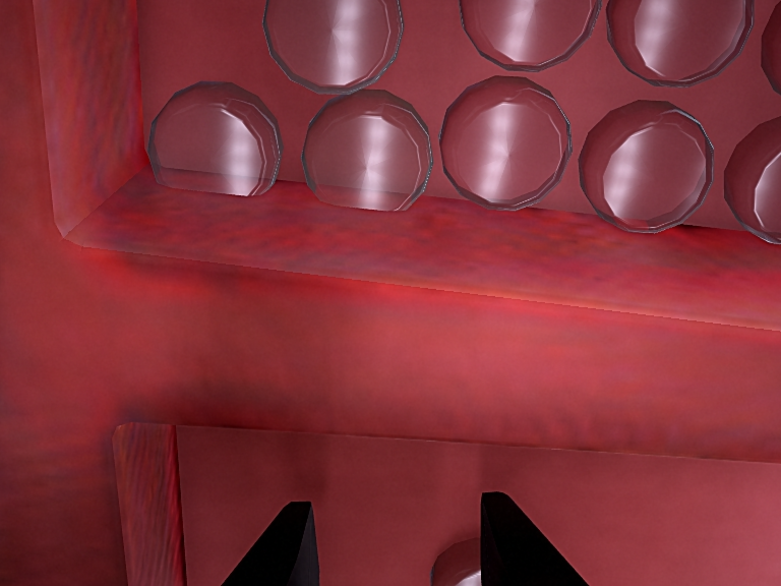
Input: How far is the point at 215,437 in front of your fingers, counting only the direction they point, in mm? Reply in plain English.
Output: The axial distance from the jaws to the point at 215,437 is 10 mm.
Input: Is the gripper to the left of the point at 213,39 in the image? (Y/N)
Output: N
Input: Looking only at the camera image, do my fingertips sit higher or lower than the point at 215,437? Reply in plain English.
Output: In the camera image, the fingertips appear lower than the point at 215,437.
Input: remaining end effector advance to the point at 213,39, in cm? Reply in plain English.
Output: The point at 213,39 lies ahead of the gripper tips, along the gripper axis, by 1.0 cm.
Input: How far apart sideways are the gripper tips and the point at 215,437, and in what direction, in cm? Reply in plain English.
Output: The sideways correction needed to align the end effector with the point at 215,437 is 2.4 cm to the left.
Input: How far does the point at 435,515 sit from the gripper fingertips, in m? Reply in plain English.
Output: The separation between the fingertips and the point at 435,515 measures 0.011 m.
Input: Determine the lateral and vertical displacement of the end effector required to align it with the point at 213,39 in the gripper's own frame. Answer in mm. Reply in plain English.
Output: In the gripper's frame, pointing the fingers straight at the point at 213,39 calls for a shift of 20 mm to the left and 60 mm up.
